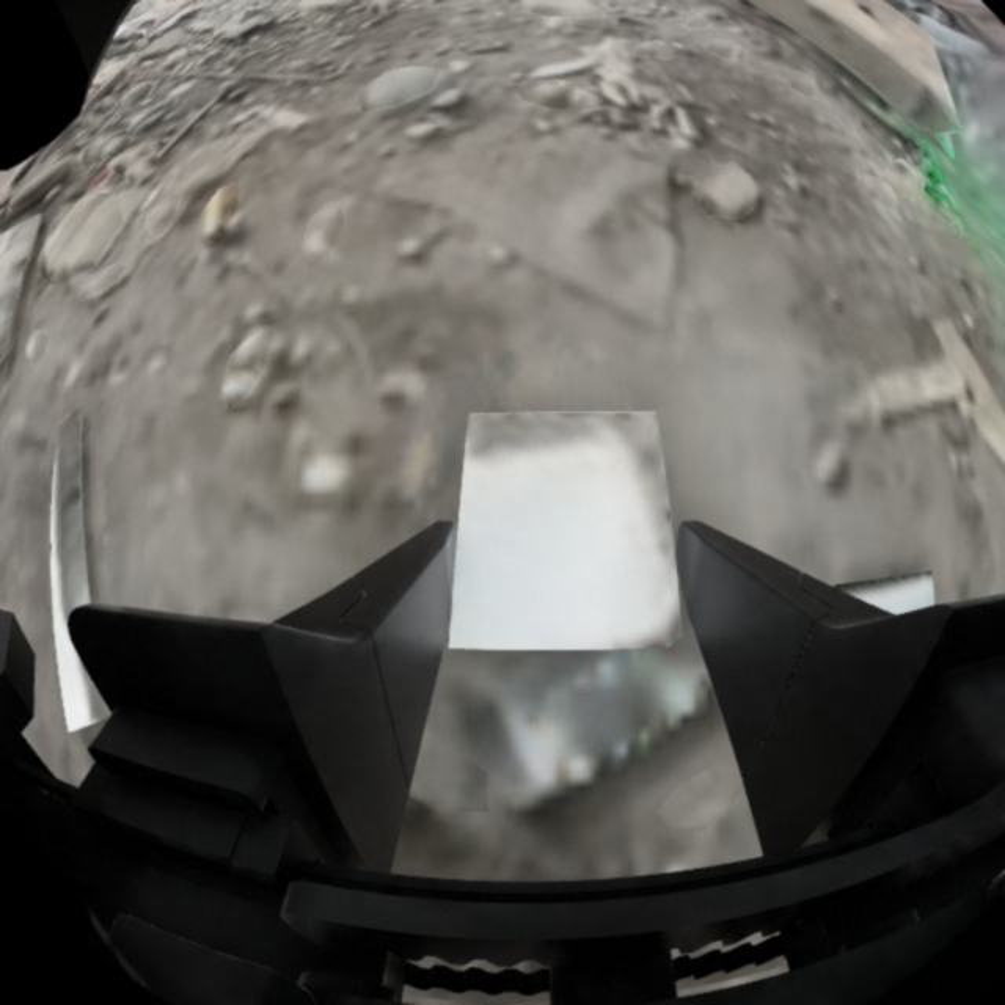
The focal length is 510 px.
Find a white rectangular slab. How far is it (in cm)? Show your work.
Location: (573, 504)
Endpoints: (457, 530), (671, 530)
Apparent size = 671 − 457 = 214 px
Physical size ≈ 4.8 cm
Depth = focal length × physical size / apparent size = 510 × 4.8 / 214 = 11.4 cm
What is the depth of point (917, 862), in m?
0.025
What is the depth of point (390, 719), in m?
0.069
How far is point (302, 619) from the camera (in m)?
0.064
